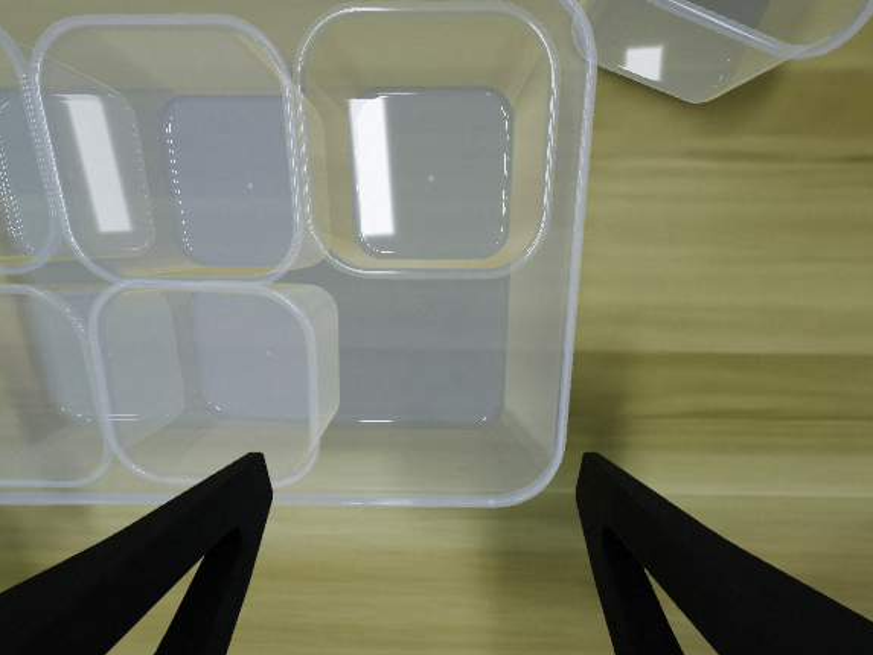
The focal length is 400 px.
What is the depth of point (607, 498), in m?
0.08
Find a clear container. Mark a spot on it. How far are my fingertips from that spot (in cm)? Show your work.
Where the fingertips would meet: pixel (423, 474), depth ≈ 9.1 cm
Clear container: pixel (186, 104), depth ≈ 18.5 cm
Ahead = object depth − fingertip depth = 18.5 − 9.1 = 9.4 cm
Right of the fingertips ≈ -11.3 cm
Down from the fingertips ≈ -13.8 cm
Straight-line distance = √(ahead² + right² + down²) = √(9.4² + (-11.3)² + (-13.8)²) = 20.2 cm
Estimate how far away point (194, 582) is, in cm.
7.4
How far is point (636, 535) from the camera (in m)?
0.07
